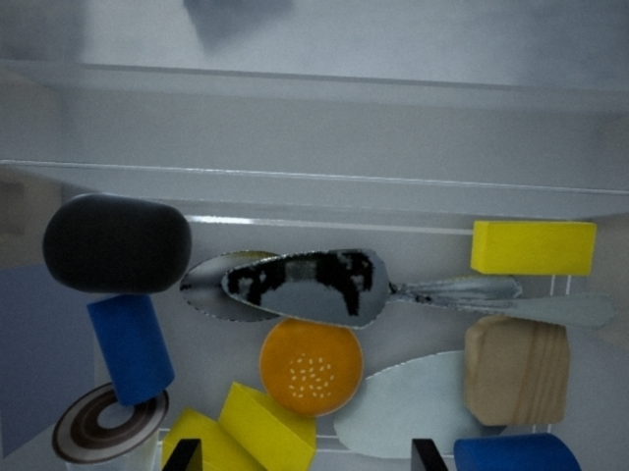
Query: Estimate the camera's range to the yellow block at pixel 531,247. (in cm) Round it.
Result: About 15 centimetres.
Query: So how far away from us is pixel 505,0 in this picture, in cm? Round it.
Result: About 16 centimetres.
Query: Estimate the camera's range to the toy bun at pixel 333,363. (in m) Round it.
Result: About 0.15 metres.
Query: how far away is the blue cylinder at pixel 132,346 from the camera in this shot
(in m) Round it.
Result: About 0.14 metres.
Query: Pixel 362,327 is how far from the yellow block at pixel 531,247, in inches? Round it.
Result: About 4 inches.
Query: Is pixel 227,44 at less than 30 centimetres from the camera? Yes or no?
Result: Yes.
